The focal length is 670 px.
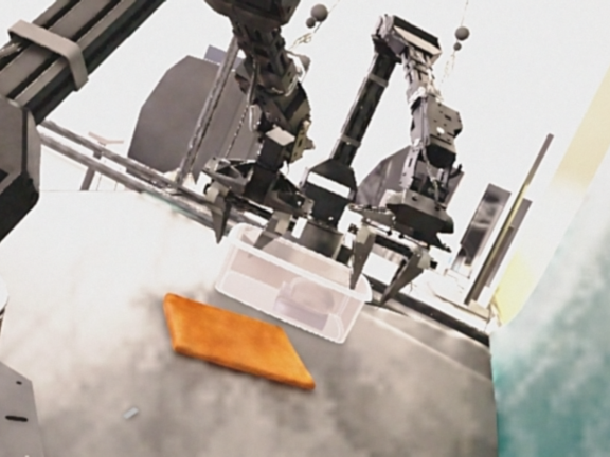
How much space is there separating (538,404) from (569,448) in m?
0.168

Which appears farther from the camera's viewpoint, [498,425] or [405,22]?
[405,22]

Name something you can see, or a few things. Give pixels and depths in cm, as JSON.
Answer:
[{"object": "monitor", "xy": [467, 307], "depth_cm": 158.9}, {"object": "orange towel", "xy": [231, 347], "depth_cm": 68.2}, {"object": "clear plastic container", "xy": [320, 293], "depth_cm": 86.3}]

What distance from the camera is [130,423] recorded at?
1.579 ft

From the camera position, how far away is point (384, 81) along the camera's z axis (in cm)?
117.4

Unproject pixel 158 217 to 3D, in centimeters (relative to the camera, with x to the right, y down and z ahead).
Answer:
(-25.0, -1.9, 112.6)

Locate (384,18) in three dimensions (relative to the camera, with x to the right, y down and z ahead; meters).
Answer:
(0.130, -0.343, 1.097)

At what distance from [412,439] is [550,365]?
0.213 m

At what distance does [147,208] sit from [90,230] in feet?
0.868

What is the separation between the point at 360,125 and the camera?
1.183 m

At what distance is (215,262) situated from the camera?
1.004 meters

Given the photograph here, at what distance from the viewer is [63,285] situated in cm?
67.0

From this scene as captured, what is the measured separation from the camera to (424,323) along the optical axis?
1124mm

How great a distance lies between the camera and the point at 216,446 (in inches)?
19.80

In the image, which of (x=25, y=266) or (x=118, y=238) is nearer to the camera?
(x=25, y=266)

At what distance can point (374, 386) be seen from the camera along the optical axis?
78.4cm

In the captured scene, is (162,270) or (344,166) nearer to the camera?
(162,270)

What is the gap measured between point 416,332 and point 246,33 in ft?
2.152
